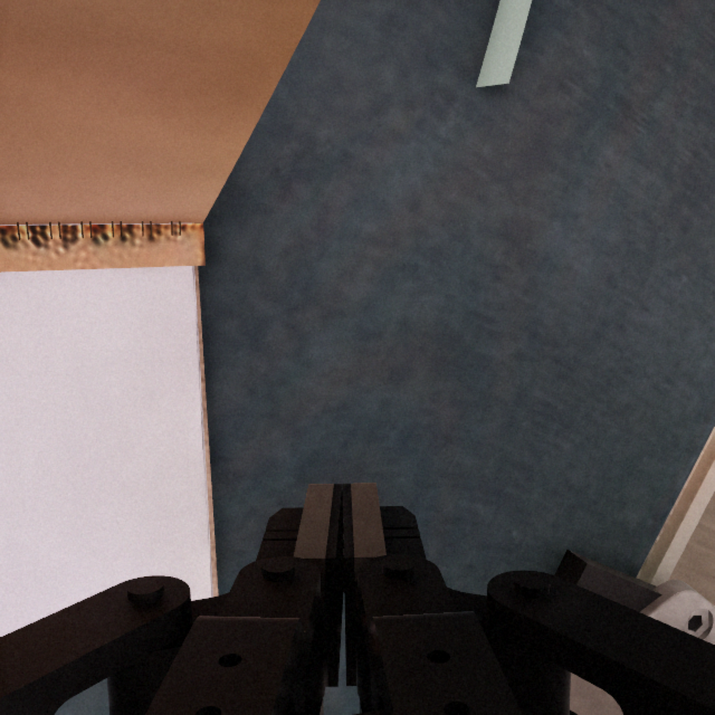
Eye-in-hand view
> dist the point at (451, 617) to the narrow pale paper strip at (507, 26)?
24.6 cm.
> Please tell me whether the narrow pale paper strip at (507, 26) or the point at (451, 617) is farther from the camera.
The narrow pale paper strip at (507, 26).
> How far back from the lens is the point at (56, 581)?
26.2 cm.
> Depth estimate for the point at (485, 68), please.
28.8 cm.
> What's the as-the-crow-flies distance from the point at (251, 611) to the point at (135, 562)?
18.3 cm.
